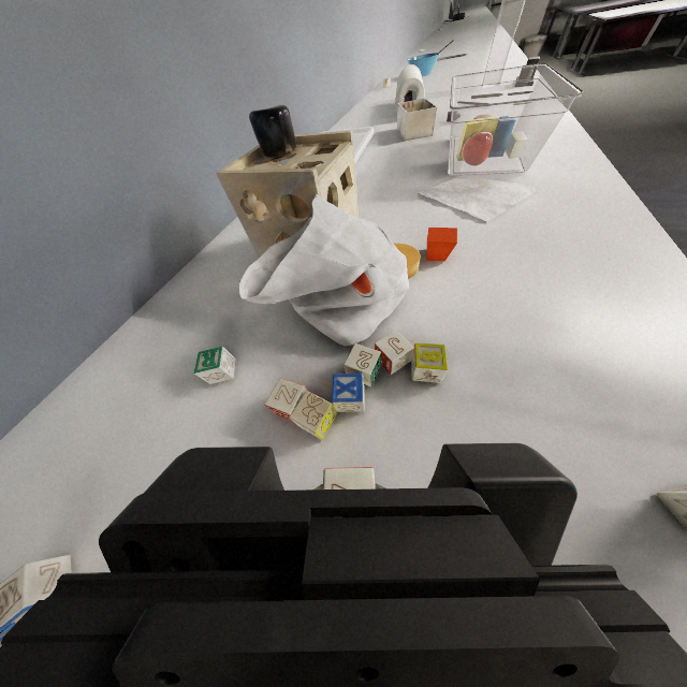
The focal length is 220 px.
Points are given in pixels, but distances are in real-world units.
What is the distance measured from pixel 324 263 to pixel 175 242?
0.354 meters

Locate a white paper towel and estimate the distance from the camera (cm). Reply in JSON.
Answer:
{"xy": [488, 195], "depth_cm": 42.7}

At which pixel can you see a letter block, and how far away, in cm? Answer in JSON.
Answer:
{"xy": [402, 355], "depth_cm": 22.5}

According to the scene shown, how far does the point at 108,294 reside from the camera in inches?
13.12

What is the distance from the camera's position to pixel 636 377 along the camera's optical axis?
21.3cm

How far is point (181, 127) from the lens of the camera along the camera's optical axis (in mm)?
384

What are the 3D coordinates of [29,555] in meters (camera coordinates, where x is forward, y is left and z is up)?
(0.194, 0.277, -0.187)

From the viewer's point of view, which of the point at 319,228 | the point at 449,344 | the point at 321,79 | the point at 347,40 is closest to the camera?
the point at 319,228

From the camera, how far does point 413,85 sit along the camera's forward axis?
2.398 ft

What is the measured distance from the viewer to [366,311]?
26.8 cm

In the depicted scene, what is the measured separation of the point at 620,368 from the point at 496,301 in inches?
5.11

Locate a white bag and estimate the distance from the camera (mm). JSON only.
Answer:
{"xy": [359, 259], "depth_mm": 254}

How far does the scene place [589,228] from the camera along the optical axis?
34.2 cm

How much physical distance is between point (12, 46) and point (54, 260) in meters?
0.208

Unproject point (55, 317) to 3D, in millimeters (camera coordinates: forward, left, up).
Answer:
(287, 376, 34)

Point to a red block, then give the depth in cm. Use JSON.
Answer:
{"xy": [443, 238], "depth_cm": 32.2}

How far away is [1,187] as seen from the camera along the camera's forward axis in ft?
0.772

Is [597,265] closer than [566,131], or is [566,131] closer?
[597,265]

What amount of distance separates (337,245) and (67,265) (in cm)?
35.9

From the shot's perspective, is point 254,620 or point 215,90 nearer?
point 254,620

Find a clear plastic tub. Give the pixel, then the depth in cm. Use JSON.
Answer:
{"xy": [486, 127], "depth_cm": 41.6}

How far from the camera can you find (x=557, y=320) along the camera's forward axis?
258 millimetres
